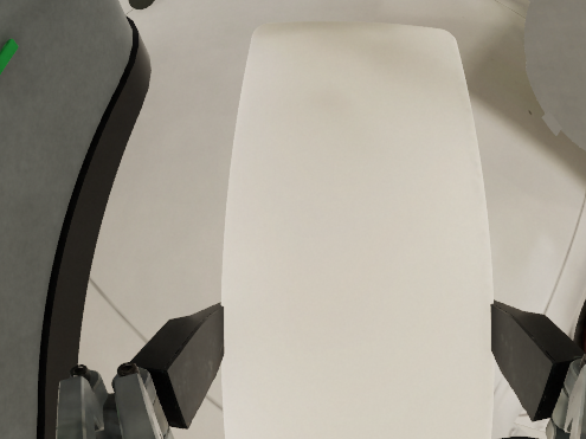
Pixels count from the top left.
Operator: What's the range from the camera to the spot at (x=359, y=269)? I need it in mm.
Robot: ~111 mm
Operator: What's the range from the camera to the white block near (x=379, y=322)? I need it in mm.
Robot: ~106 mm
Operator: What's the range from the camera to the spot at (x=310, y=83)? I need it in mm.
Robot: ~131 mm
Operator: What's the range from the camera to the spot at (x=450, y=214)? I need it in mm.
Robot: ~110 mm
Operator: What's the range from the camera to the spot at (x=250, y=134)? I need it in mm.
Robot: ~129 mm
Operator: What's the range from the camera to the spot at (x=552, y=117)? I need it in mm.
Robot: ~297 mm
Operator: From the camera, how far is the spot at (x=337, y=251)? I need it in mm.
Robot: ~113 mm
